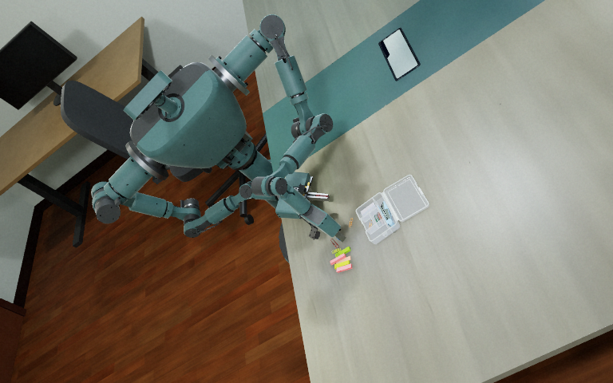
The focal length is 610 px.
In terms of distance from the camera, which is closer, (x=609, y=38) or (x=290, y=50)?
(x=609, y=38)

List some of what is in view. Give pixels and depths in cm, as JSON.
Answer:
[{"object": "clear plastic compartment box", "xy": [402, 199], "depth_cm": 177.0}]

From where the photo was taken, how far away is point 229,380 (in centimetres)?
286.1

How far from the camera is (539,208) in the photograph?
1496 millimetres

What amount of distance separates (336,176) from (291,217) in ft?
0.716

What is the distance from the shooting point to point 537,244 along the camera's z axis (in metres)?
1.450

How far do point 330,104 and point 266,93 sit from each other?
41.2cm

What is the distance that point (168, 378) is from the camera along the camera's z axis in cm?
312.1

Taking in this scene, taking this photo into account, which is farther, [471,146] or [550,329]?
[471,146]

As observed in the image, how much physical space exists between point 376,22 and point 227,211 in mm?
936

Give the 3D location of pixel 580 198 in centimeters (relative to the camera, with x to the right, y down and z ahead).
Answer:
(65.5, 1.6, 144.5)

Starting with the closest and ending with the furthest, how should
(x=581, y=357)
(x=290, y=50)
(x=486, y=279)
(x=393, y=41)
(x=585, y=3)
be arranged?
1. (x=486, y=279)
2. (x=585, y=3)
3. (x=581, y=357)
4. (x=393, y=41)
5. (x=290, y=50)

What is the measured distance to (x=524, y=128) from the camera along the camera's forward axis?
5.417 ft

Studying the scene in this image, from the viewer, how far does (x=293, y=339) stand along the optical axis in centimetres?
275.5

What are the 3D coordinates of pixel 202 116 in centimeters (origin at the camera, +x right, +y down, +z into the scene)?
(-31.5, -22.8, 182.8)

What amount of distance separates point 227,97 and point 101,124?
53.26 inches

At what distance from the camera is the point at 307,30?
2.612 m

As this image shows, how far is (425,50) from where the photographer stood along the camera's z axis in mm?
2073
